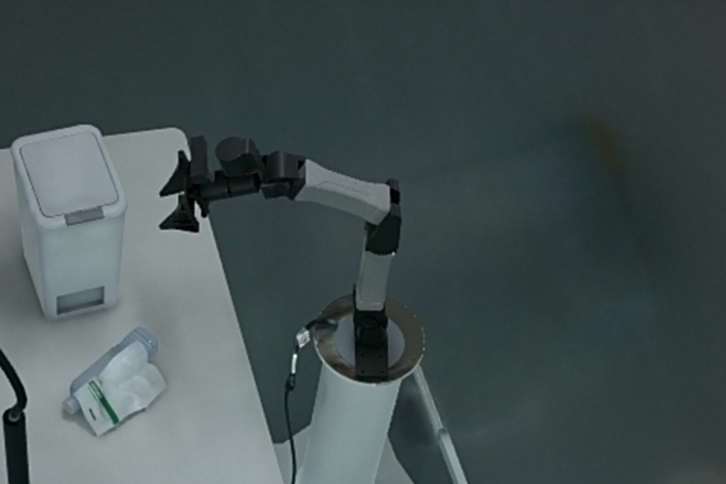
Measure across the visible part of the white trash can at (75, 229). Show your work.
Physical size ≈ 40.1 cm
Opposite edges: (62, 129), (86, 311)
Apparent size = √((86 − 62)² + (311 − 129)²) = 184 px
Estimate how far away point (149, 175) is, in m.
3.834
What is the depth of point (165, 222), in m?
3.231
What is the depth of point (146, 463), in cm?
341.4
